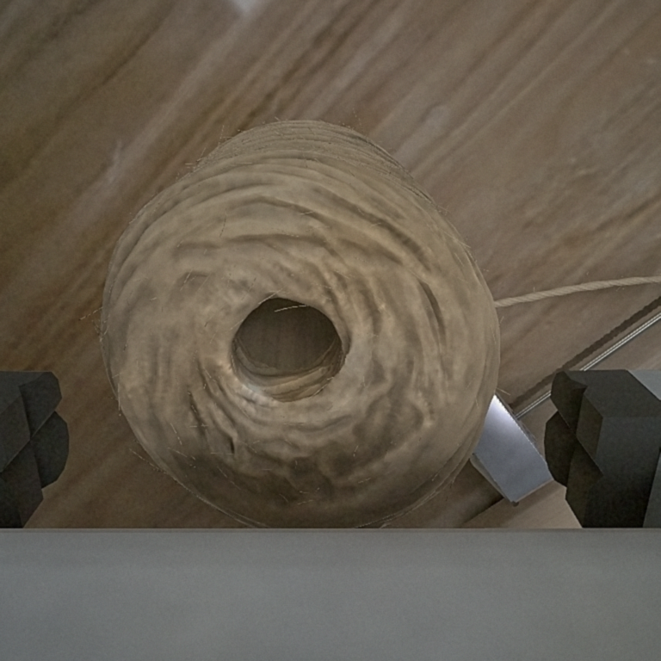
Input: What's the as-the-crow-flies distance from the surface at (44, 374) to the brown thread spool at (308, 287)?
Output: The Euclidean distance from the surface at (44, 374) to the brown thread spool at (308, 287) measures 42 mm.
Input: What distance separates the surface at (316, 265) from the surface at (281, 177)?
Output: The distance of the surface at (316, 265) from the surface at (281, 177) is about 13 mm.
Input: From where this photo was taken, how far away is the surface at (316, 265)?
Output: Along the camera's viewing axis, the surface at (316, 265) is 87 mm out.
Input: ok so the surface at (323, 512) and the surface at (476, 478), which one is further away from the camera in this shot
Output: Ranking the surface at (323, 512) and the surface at (476, 478) by depth, the farther comes out as the surface at (476, 478).
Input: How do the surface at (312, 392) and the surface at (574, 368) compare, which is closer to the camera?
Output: Looking at the surface at (312, 392) and the surface at (574, 368), the camera sits closer to the surface at (312, 392).
